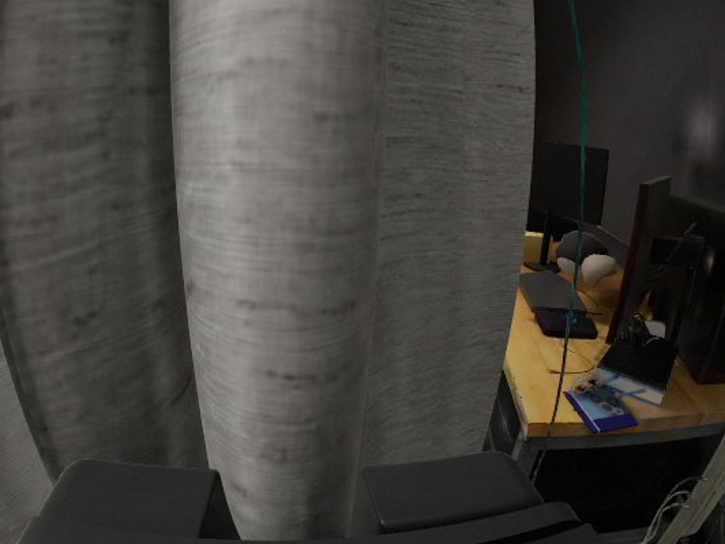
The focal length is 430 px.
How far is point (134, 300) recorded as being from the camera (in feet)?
0.24

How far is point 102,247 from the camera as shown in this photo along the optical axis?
6.4 cm

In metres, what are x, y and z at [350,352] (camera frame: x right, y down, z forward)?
(-0.002, 0.013, 0.071)

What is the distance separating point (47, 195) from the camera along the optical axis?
55mm

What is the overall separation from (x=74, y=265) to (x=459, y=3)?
0.19 metres

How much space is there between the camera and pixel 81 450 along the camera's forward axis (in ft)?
0.22

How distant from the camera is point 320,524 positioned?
8.1 centimetres

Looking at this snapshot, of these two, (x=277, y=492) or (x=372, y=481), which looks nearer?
(x=372, y=481)

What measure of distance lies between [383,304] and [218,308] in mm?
146

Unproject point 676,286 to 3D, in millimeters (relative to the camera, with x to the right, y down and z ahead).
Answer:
(1081, 65, 1208)

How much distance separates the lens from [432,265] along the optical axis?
0.706ft

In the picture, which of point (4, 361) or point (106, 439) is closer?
point (106, 439)

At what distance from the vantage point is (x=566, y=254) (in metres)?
1.78

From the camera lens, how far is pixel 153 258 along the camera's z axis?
7.6cm

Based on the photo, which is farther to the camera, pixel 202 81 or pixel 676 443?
pixel 676 443

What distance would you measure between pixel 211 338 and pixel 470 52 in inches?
7.09

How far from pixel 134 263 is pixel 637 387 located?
1255mm
